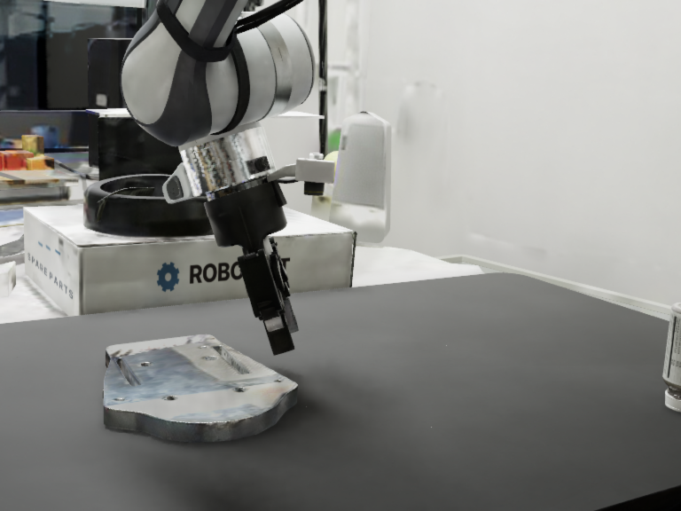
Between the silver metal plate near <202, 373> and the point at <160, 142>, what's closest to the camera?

The silver metal plate near <202, 373>.

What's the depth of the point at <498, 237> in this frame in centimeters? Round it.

261 centimeters.

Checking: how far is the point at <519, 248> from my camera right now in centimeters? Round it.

256 centimeters.

